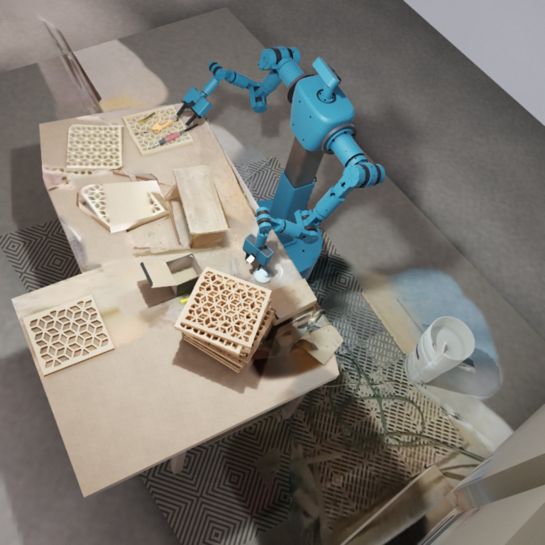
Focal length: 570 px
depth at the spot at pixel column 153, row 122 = 314 centimeters
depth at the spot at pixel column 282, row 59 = 274 centimeters
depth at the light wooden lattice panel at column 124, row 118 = 309 centimeters
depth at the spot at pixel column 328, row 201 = 256 centimeters
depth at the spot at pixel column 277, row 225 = 256 centimeters
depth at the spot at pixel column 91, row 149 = 294 centimeters
